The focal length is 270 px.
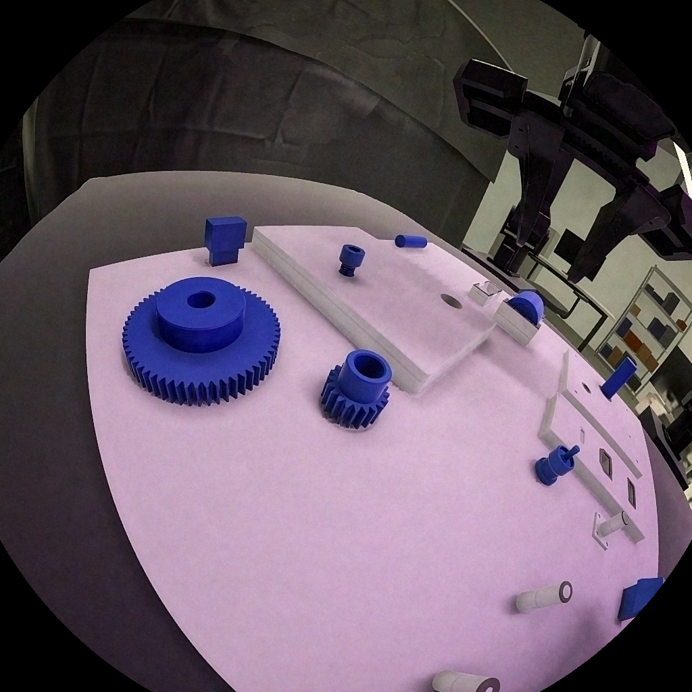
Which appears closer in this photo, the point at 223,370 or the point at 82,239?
the point at 223,370

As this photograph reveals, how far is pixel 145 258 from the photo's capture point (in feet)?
0.419

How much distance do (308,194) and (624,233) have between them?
16.89 inches

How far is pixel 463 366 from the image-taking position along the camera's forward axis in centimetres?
14.1

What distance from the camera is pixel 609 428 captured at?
0.130 metres

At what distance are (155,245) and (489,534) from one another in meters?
0.247

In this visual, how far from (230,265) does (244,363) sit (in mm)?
88

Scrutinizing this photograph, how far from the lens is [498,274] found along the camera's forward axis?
42.5cm

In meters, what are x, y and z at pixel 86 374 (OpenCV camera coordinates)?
(-0.101, 0.011, 0.072)

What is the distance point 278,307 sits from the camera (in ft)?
0.425

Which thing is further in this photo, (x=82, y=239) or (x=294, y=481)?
(x=82, y=239)

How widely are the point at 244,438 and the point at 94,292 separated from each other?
0.112 meters

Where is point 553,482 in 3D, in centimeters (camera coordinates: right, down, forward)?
(9.6, 6.3, 8.9)

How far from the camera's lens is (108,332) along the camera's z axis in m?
0.083

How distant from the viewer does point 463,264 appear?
1.061 ft

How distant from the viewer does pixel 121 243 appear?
0.144m

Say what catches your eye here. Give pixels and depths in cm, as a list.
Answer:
- small blue gear [344, 392]: 8.7 cm
- small blue block [217, 238]: 12.9 cm
- large blue cylinder [528, 303]: 18.5 cm
- small blue fastener [348, 257]: 13.8 cm
- short blue cylinder [613, 386]: 16.3 cm
- large blue gear [215, 356]: 8.3 cm

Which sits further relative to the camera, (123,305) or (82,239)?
(82,239)
